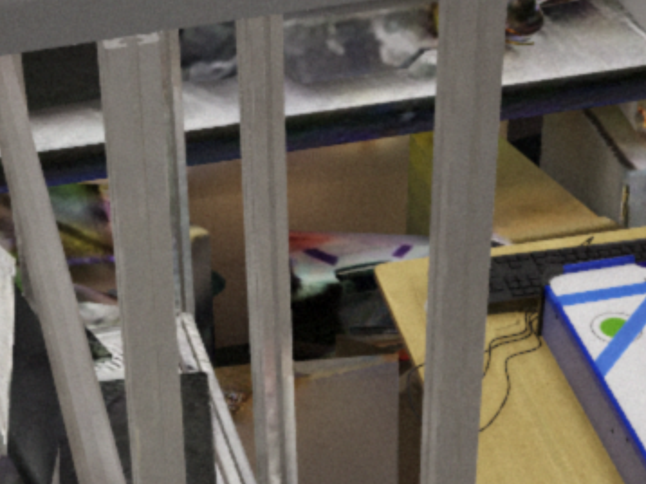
### Let me know the depth of point [414, 320]. (Unit: feet) A rough figure will do.
10

### I need to know: is point [634, 250] nearer the camera than point [605, 204] is?
yes

### distance from camera to point [486, 400] (feet)? A rough figure will do.
9

### From this vantage point, how far off is point [558, 121] (feet)? A rough figure will do.
12

### How far away does point [580, 437] sit from the point where this was shot (feet)? A rough figure will do.
9

### Tell me the distance between point [558, 121] and point [486, 400]. (Unit: feet) A rough figure will do.
4

### Give me the range from the camera to point [536, 336]. (Unit: feet) A rough figure will do.
10

